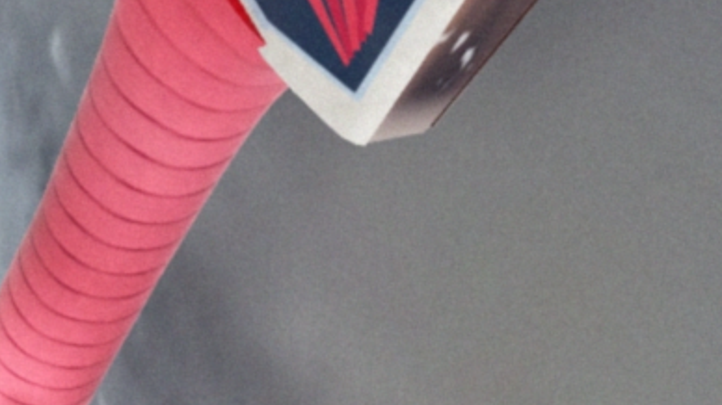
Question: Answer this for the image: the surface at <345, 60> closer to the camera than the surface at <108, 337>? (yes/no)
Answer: Yes.

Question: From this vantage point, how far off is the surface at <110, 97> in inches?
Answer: Approx. 10.2 inches.

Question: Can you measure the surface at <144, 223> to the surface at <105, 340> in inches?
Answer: Approx. 2.2 inches.

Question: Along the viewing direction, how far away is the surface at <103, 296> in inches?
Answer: Approx. 11.9 inches.

